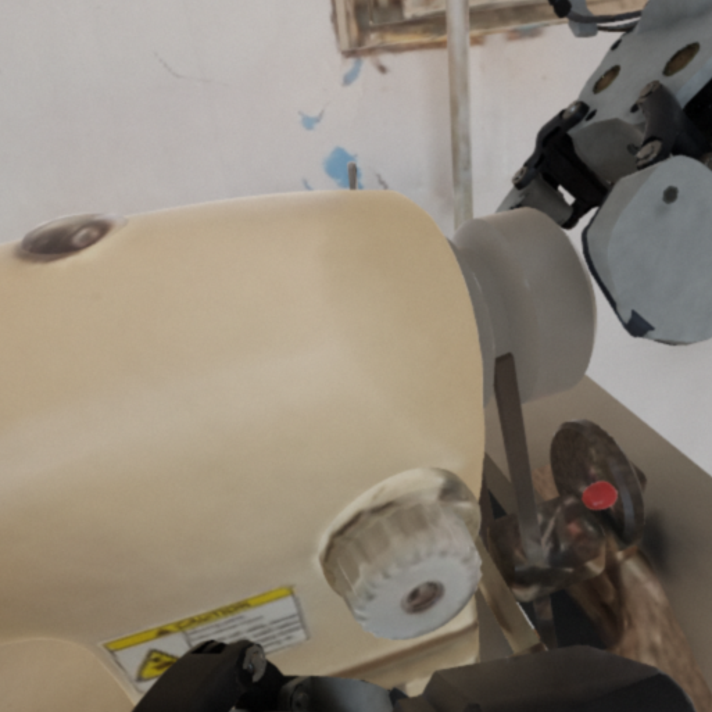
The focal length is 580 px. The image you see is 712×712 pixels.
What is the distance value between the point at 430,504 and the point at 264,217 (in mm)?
97

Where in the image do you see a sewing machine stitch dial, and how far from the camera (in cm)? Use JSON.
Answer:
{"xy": [429, 571], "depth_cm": 16.2}

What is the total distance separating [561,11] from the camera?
0.250 metres

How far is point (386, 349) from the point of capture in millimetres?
154

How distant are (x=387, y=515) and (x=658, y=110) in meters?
0.150

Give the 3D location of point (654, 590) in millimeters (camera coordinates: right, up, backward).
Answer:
(157, -124, -294)

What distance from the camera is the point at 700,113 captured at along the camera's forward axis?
19.5 centimetres

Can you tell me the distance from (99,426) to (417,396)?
0.265 feet

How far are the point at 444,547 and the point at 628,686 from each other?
3.45 inches

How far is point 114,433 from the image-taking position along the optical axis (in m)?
0.141

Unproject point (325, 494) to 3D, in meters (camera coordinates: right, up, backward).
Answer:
(-0.009, -0.040, -0.164)

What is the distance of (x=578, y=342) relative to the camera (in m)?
0.193

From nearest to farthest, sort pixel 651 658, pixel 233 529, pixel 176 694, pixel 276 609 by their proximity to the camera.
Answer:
pixel 176 694, pixel 233 529, pixel 276 609, pixel 651 658

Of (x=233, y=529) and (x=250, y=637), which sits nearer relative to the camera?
(x=233, y=529)

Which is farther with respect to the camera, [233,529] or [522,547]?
[522,547]

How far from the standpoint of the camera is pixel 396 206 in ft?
0.584

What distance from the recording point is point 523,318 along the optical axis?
0.189 m

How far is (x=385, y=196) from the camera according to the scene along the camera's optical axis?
18.7 cm
